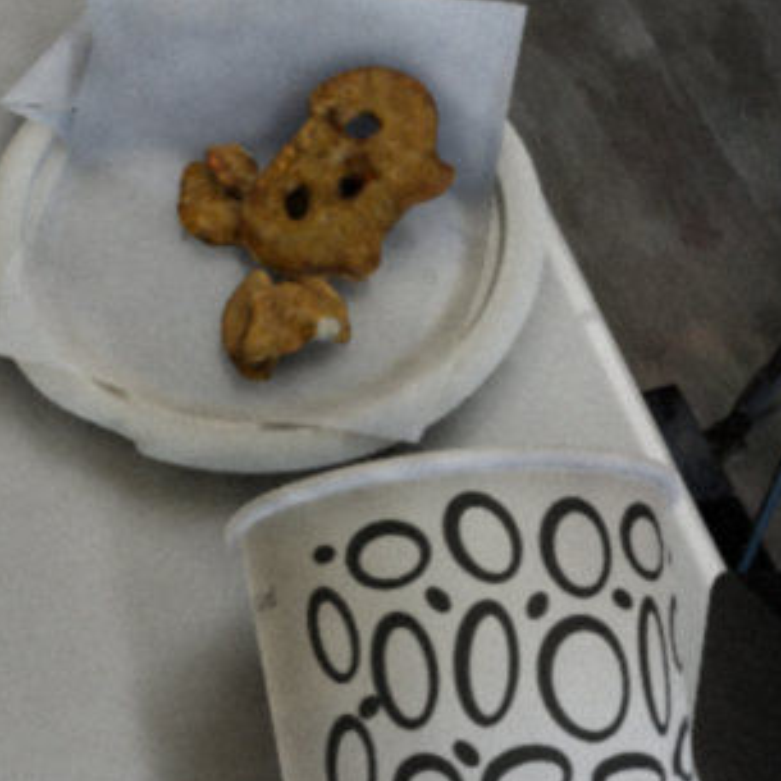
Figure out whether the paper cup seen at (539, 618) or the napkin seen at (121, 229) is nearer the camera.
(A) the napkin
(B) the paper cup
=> B
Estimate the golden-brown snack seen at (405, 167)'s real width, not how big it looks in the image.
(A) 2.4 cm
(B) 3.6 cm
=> B
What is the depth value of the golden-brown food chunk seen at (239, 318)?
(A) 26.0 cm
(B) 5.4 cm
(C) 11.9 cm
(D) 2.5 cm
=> A
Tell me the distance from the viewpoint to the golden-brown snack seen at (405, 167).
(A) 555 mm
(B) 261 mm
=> B
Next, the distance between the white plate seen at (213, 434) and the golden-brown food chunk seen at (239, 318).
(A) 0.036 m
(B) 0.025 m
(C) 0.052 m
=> A
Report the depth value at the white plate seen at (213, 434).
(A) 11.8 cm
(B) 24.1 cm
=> B
